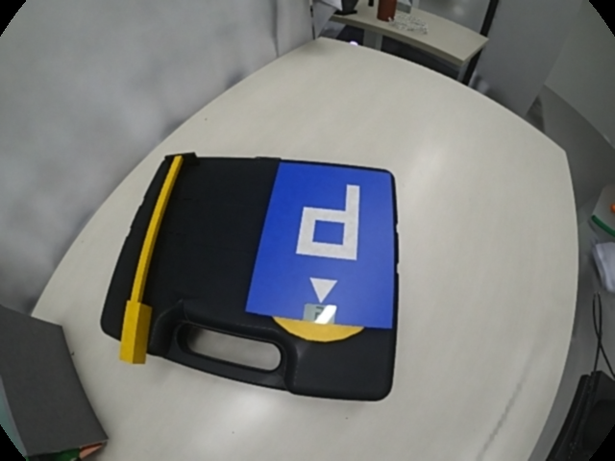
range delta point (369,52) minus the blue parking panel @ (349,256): 11.8 inches
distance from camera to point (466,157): 12.7 inches
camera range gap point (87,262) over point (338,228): 2.3 inches
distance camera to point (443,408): 7.0 inches
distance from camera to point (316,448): 6.7 inches
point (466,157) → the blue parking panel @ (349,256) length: 11.3 inches
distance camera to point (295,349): 6.4 inches
